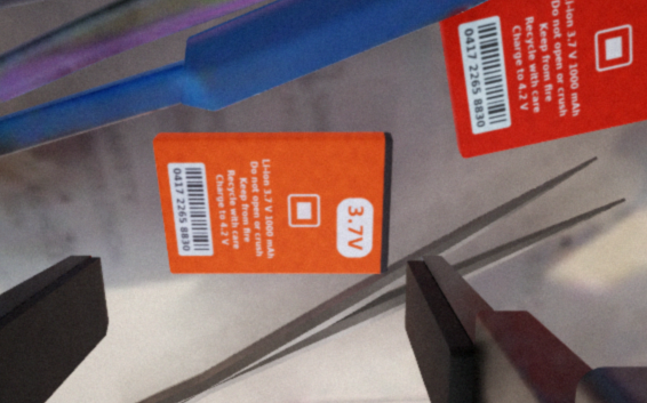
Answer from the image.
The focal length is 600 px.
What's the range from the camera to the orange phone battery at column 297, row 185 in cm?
13.3 centimeters

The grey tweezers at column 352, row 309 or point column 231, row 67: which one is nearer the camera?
Point column 231, row 67

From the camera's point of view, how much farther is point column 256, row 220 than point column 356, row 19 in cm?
2.3 centimeters

